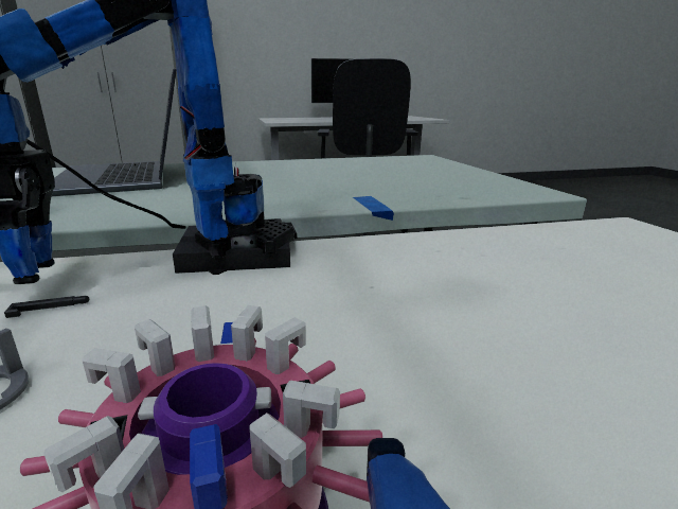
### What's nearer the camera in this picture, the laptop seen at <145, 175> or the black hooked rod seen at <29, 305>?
The black hooked rod, I think.

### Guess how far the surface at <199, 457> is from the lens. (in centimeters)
The camera is 8.6 cm from the surface at <199, 457>.

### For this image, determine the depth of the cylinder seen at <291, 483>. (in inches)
That's 3.8 in.

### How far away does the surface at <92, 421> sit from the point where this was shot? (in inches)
Roughly 4.7 in from the viewpoint.

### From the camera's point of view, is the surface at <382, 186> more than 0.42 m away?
Yes

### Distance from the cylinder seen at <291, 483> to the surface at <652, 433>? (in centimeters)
Looks like 23.0 cm.

